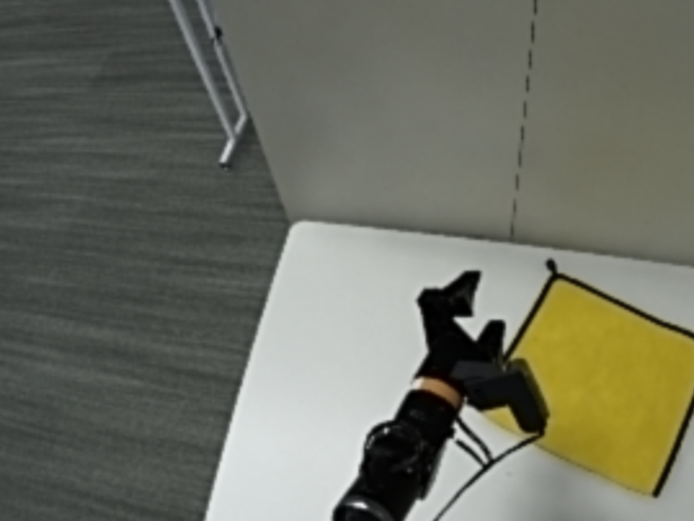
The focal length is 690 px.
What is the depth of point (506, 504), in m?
0.969
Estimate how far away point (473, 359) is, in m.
0.705
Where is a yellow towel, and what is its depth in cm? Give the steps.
Position in the image: (630, 388)
Opposite edges: (513, 339), (690, 420)
Span in pixels = √((690 - 513)² + (420 - 339)²) = 195 px
Physical span ≈ 30.5 cm
Depth = focal length × physical span / span in pixels = 690 × 30.5 / 195 = 107.9 cm
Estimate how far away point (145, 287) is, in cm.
204.3
